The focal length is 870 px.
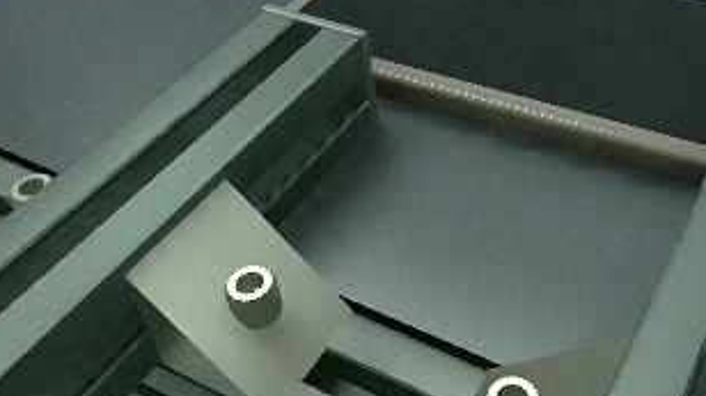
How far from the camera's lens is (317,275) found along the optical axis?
183 mm

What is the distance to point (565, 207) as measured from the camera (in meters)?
0.194

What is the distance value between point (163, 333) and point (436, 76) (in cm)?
9.3

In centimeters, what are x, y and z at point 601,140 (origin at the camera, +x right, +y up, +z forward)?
(5.8, 1.3, 19.7)

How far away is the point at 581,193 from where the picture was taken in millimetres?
196

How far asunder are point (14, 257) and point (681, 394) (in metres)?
0.117

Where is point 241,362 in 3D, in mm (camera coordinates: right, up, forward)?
(-20, -31, 169)

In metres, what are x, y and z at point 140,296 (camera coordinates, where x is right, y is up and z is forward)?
(-0.038, -0.018, 0.165)

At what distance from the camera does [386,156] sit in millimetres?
213

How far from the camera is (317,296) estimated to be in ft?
0.595

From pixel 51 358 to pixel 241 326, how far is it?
3.4cm

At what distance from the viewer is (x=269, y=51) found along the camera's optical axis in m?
0.214

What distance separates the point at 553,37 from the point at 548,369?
10.5 cm

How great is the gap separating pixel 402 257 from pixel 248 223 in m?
0.034

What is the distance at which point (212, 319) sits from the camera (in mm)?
169

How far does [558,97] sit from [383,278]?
64 millimetres

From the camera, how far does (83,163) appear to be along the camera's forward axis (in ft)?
0.598

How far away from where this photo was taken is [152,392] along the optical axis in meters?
0.204
